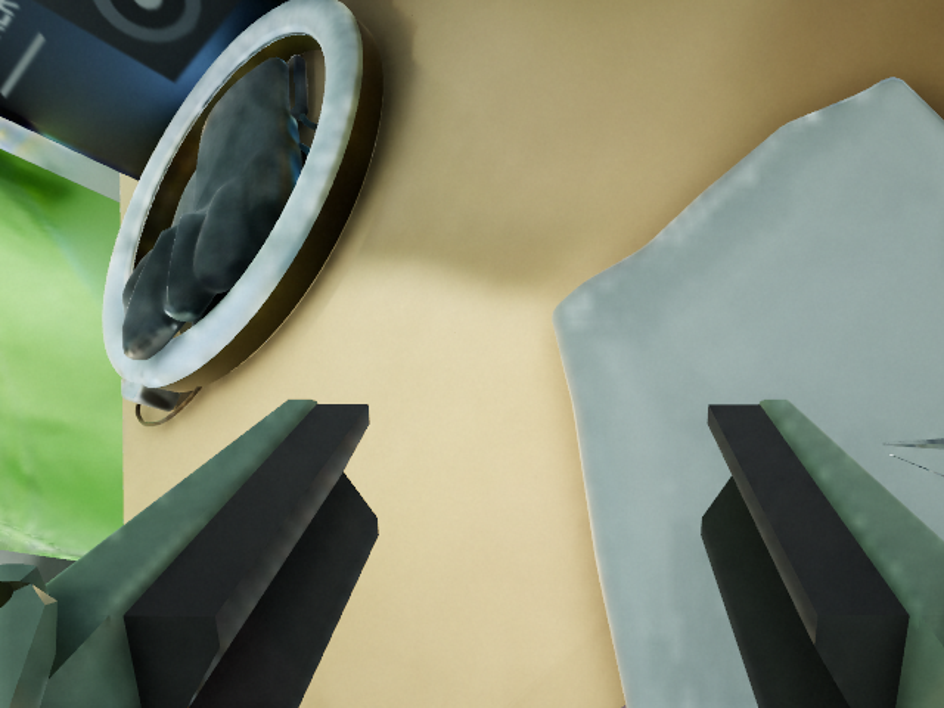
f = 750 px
What planar move lines the claw up with the white ring lamp at (283, 36), no forward motion? Give it in mm.
Answer:
171 left, then 105 up
How far left or right should I steer the arm to line up with the surface at (180, 434)? Give it in mm.
Answer:
207 left
How far to go forward till I'm level with the white ring lamp at (283, 36)? Give it in mm. Number only.
Answer:
396
